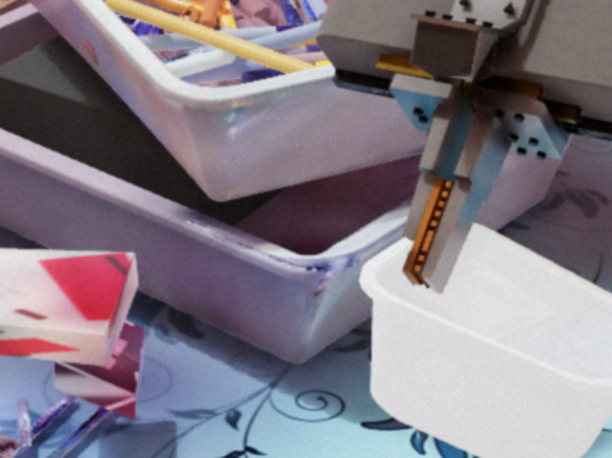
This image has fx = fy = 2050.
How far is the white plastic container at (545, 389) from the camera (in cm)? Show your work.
Real span ≈ 9.7 cm
Opposite edges: (360, 279), (611, 413)
Span in the image = √((611 − 360)² + (413 − 279)²) = 285 px
Depth = focal length × real span / span in the image = 2050 × 9.7 / 285 = 69.8 cm
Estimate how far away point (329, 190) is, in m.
1.123
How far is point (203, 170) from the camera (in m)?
0.952
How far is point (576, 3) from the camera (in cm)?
75.0
